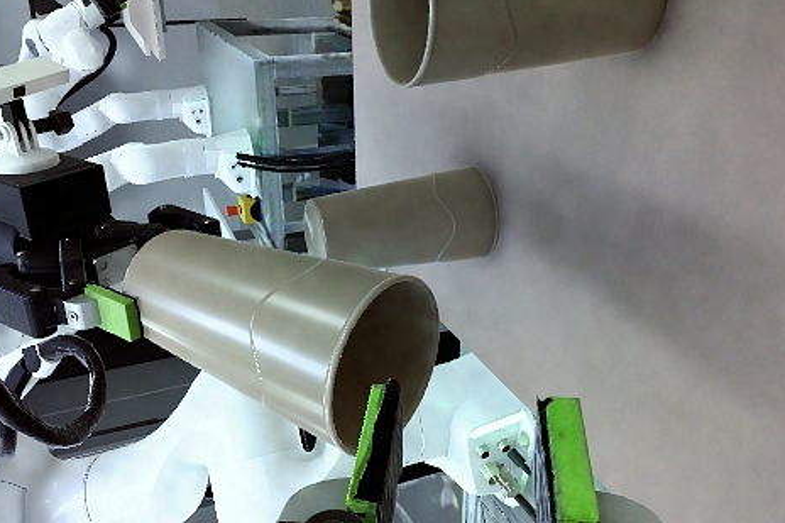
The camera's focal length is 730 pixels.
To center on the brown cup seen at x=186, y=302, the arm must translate left.
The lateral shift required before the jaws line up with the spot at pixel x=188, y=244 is fifteen centimetres to the left.
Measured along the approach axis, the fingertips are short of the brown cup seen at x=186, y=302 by eighteen centimetres.
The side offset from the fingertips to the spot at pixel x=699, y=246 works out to fourteen centimetres to the right.
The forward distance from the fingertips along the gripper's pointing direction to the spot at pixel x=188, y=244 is twenty-one centimetres.
